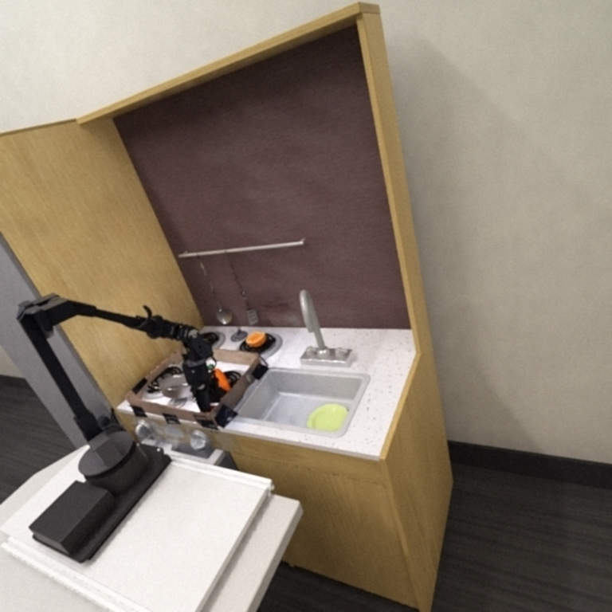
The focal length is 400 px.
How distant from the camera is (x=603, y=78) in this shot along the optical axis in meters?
0.675

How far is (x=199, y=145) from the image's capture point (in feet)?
3.214

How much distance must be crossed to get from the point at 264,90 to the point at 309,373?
2.053 feet

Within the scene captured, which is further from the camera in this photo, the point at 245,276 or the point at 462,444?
the point at 462,444

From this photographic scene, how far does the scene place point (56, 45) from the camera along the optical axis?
3.635 ft

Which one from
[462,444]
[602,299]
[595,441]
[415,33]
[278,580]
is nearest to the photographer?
[415,33]

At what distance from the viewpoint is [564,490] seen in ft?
3.657

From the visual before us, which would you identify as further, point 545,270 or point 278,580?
point 278,580

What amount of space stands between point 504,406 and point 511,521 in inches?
11.96

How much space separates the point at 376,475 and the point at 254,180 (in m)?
0.699

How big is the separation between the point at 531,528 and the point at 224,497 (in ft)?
2.789

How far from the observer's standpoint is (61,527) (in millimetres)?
662

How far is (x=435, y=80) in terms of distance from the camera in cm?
77.8

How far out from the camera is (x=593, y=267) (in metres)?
0.830

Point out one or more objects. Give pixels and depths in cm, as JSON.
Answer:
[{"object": "tap spout", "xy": [304, 297], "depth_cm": 84.1}, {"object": "silver metal pot", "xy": [170, 385], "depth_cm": 103.2}, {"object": "cardboard fence", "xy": [226, 400], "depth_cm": 89.4}]

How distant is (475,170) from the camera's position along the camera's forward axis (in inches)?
32.67

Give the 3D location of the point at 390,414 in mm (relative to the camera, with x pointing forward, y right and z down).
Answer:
(768, 162, 207)

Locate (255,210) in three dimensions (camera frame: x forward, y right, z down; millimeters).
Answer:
(1010, -127, -239)
